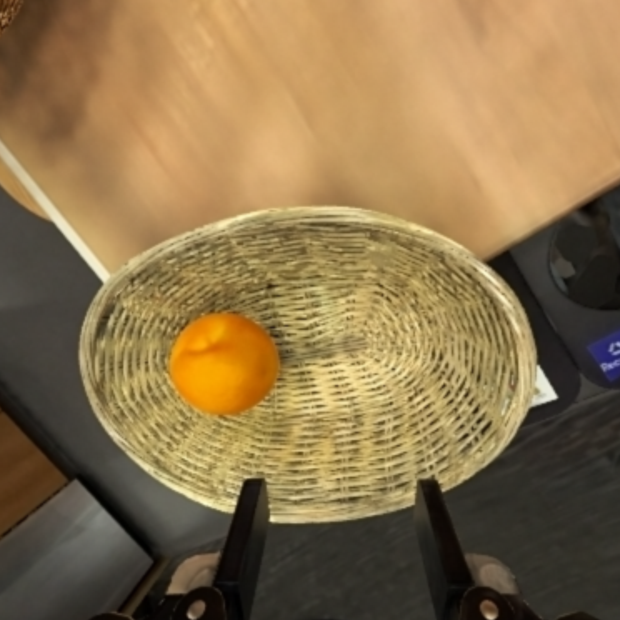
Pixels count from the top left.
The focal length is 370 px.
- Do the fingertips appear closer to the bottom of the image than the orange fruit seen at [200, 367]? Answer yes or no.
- Yes.
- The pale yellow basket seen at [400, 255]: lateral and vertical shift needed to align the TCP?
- Right: 1.0 in, up: 2.8 in.
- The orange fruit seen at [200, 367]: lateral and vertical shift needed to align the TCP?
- Left: 2.7 in, up: 0.7 in.
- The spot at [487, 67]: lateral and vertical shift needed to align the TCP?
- Right: 2.5 in, up: 5.8 in.
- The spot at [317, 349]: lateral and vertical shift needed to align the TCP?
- Left: 0.5 in, up: 0.3 in.
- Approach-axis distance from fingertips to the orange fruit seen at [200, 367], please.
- Approx. 2.3 in.
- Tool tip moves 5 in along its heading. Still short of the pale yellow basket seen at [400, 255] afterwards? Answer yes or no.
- No.
